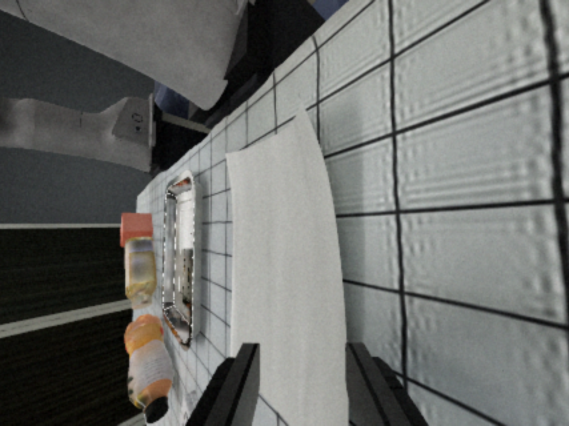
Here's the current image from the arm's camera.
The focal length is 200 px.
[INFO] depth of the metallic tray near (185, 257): 35 centimeters
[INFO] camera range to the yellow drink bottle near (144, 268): 53 centimeters
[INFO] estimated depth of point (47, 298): 101 centimeters
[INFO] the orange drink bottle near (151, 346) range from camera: 40 centimeters
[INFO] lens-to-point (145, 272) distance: 52 centimeters
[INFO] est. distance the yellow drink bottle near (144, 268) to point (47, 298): 93 centimeters
